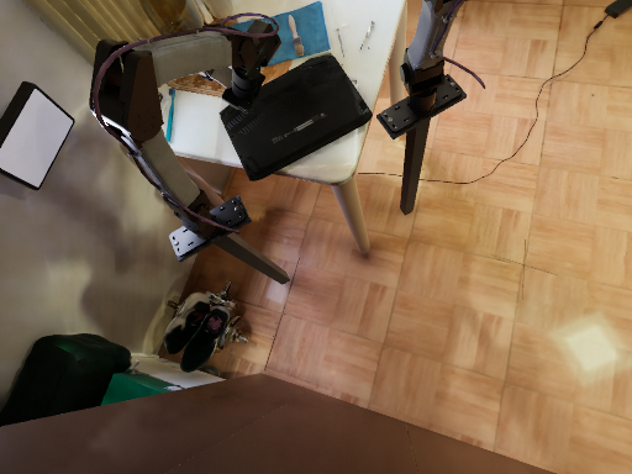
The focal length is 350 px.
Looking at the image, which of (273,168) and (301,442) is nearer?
(301,442)

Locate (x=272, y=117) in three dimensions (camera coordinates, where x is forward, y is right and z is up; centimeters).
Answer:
(95.1, -11.8, 32.2)

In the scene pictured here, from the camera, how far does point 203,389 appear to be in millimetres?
945

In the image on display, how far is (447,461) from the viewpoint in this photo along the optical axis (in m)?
0.891

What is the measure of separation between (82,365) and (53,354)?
0.287ft

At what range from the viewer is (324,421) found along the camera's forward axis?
3.031ft

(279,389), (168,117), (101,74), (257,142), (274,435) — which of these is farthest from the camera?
(279,389)

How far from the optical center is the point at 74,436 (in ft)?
1.652

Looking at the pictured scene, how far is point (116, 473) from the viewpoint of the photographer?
1.453 feet

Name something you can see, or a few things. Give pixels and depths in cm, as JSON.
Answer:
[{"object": "blue cloth", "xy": [314, 29], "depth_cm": 104.0}, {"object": "sneaker", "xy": [199, 357], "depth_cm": 133.8}, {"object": "black laptop", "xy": [316, 119], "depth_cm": 92.0}]

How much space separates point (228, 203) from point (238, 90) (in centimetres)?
26.8

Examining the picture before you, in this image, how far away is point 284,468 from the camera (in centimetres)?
56.7

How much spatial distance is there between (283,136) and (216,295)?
797 mm

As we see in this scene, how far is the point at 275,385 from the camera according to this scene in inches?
50.25

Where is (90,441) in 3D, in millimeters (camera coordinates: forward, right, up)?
(503, -322, -292)

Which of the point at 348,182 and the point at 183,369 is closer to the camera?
the point at 348,182

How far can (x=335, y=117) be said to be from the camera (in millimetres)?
911

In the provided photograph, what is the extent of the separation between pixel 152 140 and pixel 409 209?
1.126 meters
